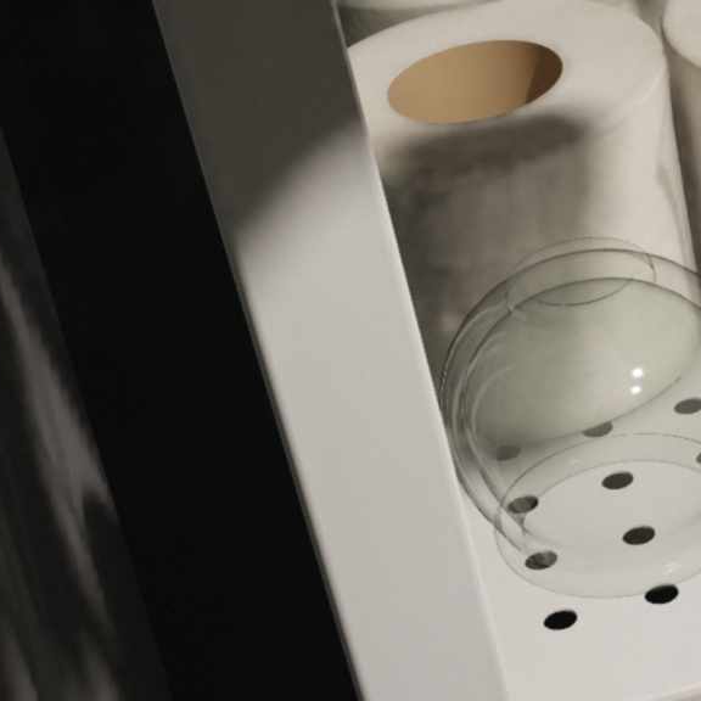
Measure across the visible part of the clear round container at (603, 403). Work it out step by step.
True span ~ 8.7 cm
Endpoints: (563, 241), (651, 591)
Span in the image = sqrt((651 - 563)**2 + (591 - 241)**2) = 361 px
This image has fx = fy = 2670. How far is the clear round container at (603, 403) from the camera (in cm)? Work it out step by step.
Distance from the camera = focal length * true span / span in the image = 2670 * 8.7 / 361 = 64.3 cm
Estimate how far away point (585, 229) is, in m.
0.677
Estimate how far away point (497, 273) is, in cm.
67.8
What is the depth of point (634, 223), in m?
0.686
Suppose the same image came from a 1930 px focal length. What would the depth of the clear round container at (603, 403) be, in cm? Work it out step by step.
Distance from the camera = focal length * true span / span in the image = 1930 * 8.7 / 361 = 46.5 cm
